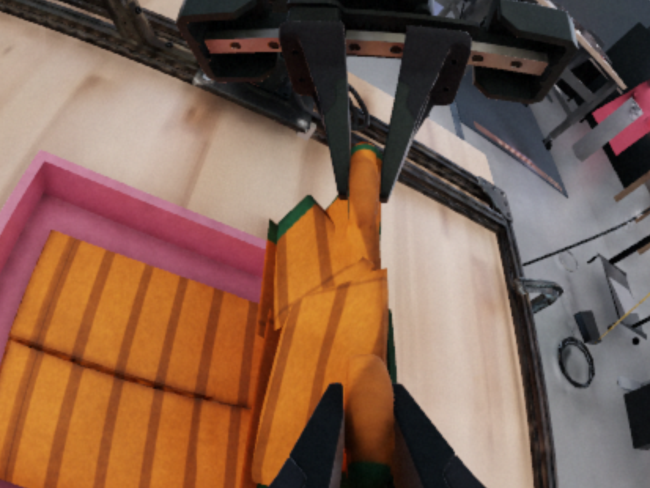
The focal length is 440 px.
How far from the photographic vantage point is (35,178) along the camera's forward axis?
0.245m

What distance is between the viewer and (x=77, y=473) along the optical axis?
0.194 meters

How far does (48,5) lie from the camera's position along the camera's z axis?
0.347m

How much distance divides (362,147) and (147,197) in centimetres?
16.8

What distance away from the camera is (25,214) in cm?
25.1

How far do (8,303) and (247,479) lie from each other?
19.2 cm

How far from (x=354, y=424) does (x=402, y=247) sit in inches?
14.06

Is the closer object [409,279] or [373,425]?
[373,425]

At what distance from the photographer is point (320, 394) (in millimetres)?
147

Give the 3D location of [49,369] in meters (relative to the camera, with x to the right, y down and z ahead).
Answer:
(-0.160, 0.071, 0.215)

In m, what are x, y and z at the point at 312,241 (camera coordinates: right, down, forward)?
(-0.006, -0.001, 0.206)

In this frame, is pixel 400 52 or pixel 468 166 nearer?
pixel 400 52

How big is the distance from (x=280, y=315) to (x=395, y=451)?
0.096 m

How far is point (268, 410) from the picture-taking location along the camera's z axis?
0.542 ft

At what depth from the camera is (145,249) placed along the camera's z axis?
29.9 cm

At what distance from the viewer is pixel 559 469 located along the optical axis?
156.2 cm

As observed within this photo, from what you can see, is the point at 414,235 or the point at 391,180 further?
the point at 414,235
